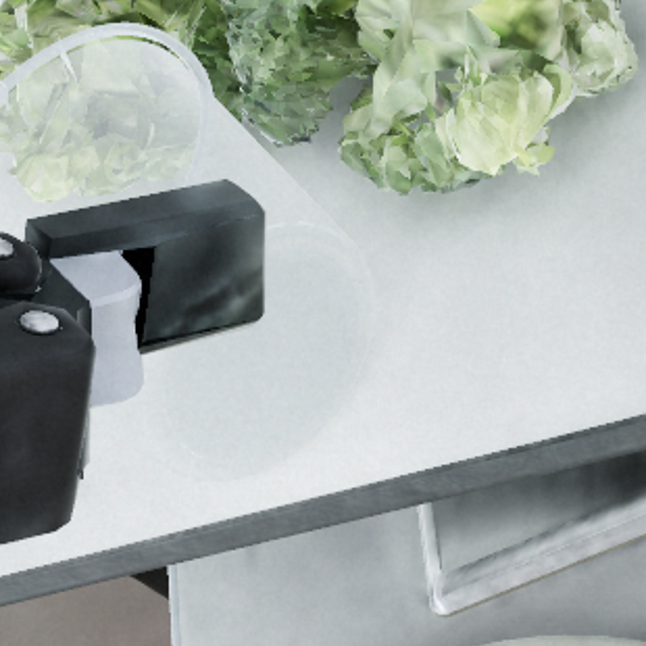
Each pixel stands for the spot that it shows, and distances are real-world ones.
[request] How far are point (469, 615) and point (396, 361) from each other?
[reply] That's roughly 0.065 meters.
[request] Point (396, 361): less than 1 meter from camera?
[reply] Yes
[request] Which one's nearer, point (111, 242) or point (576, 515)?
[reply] Should be point (111, 242).
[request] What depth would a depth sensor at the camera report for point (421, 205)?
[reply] Roughly 0.505 meters from the viewpoint.
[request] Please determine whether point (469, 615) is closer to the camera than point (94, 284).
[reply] No
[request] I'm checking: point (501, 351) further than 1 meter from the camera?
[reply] No
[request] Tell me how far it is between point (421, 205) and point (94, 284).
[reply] approx 0.177 meters
